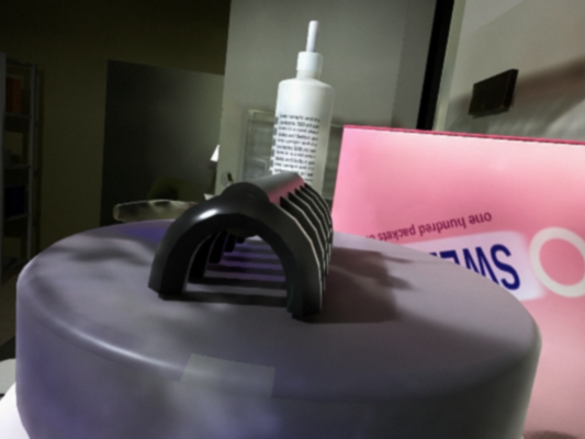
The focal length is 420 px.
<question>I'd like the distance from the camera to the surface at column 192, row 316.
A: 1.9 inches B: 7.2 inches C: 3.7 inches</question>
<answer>A</answer>
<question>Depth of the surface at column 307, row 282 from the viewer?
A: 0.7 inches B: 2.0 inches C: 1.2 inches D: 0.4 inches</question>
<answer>B</answer>
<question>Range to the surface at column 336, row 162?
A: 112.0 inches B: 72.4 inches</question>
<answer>B</answer>
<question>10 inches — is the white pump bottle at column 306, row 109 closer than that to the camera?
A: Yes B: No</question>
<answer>B</answer>
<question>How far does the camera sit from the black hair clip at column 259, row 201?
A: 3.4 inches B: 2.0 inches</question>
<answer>B</answer>
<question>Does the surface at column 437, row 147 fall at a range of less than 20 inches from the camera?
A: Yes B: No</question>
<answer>A</answer>
